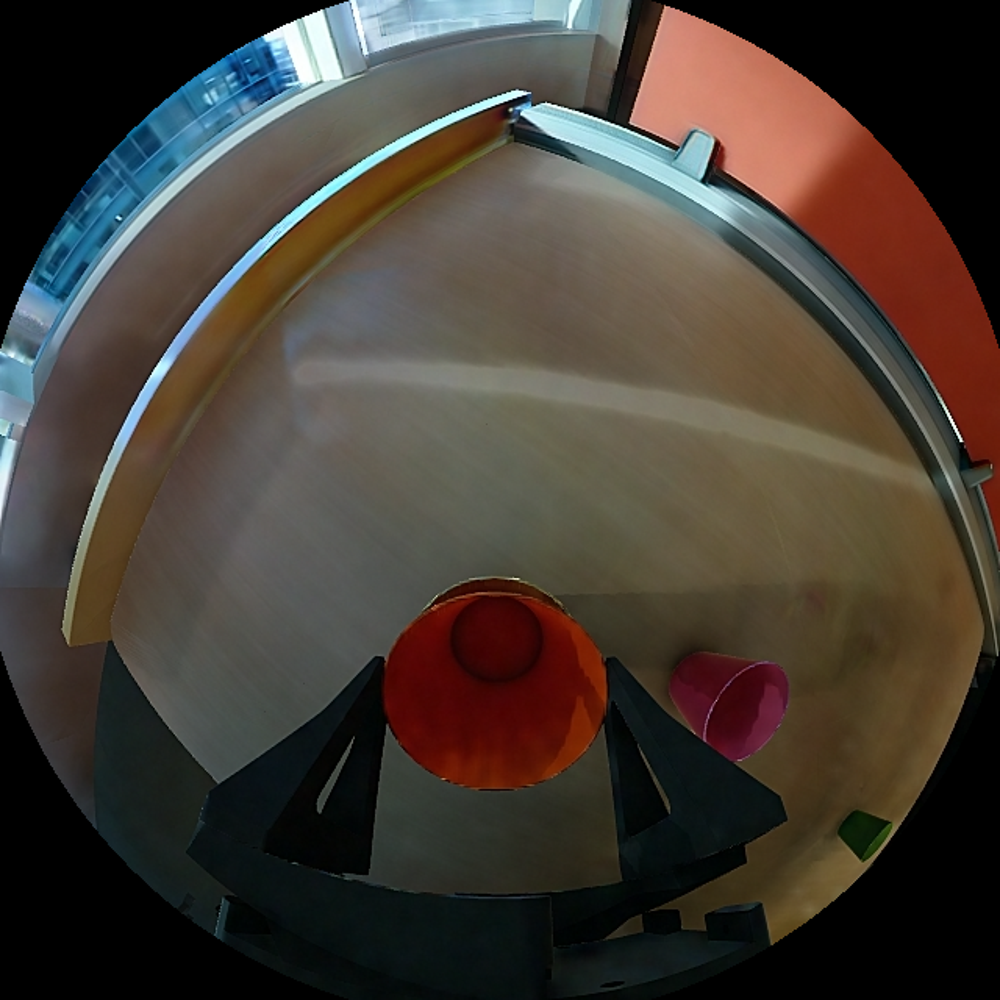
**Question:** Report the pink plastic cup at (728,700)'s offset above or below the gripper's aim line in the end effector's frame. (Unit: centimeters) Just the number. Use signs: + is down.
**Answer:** +14.7

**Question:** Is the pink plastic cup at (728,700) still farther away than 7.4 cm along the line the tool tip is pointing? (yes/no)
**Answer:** no

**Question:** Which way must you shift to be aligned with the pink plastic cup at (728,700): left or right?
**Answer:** right

